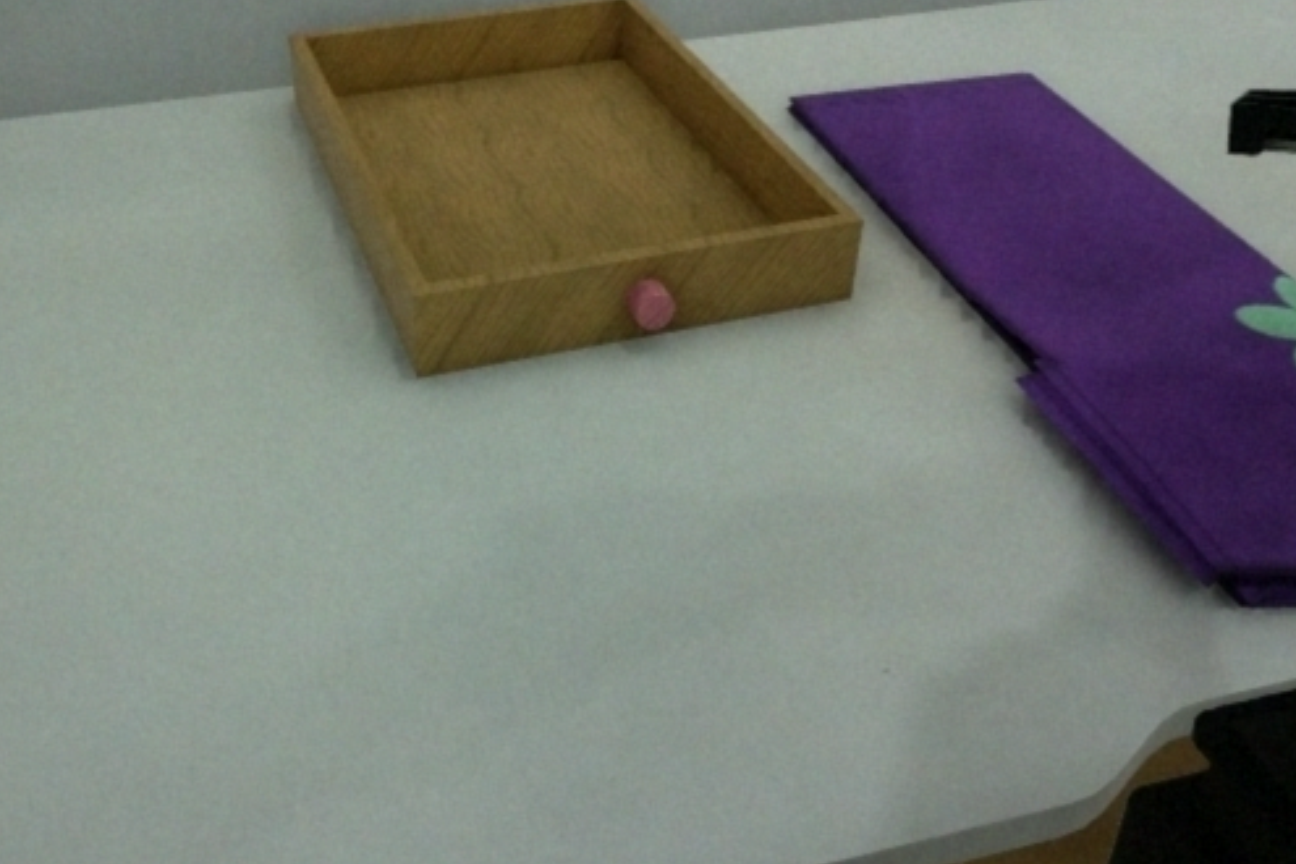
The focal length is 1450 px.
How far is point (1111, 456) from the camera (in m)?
0.565
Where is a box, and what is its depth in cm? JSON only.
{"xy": [498, 121], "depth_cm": 82.7}
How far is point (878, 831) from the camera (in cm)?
44.3
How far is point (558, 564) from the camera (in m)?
0.539
